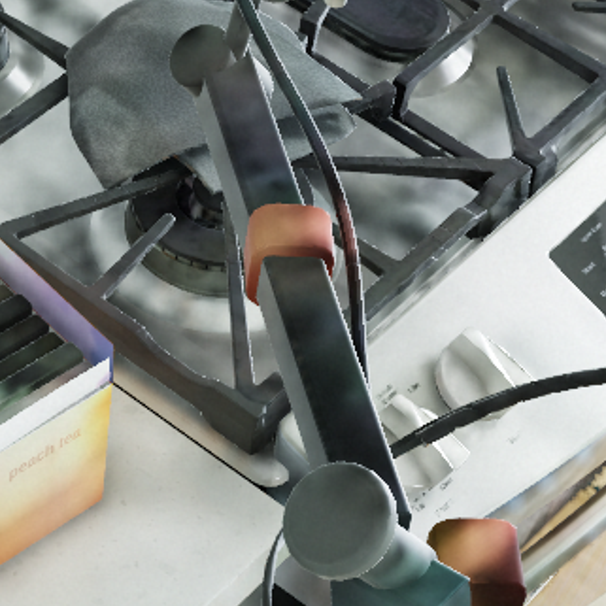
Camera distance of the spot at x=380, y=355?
~1.27 m

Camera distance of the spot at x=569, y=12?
~1.59 m

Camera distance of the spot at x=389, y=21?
~1.52 m

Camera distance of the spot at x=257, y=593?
~1.29 m

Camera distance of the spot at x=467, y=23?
~1.46 m

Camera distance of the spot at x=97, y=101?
~1.34 m

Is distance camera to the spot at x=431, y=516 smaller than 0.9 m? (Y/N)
N

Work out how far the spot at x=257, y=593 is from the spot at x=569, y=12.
~0.54 m

